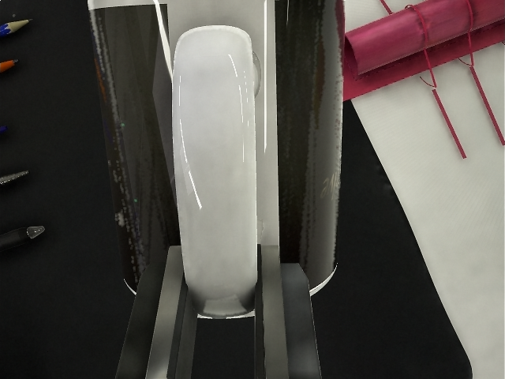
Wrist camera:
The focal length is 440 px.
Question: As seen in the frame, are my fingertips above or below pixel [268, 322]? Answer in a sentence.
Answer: The fingertips appear above pixel [268, 322] in the frame.

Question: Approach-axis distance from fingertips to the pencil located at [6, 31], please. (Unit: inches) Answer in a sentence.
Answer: In the pointing direction, the distance still to close between the jaws and the pencil located at [6, 31] is 9.7 in.

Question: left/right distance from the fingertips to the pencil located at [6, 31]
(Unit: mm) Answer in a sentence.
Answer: Measured left/right from the fingertips, the pencil located at [6, 31] sits 176 mm left.

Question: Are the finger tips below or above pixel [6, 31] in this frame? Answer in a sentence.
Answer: The finger tips appear below pixel [6, 31] in the frame.

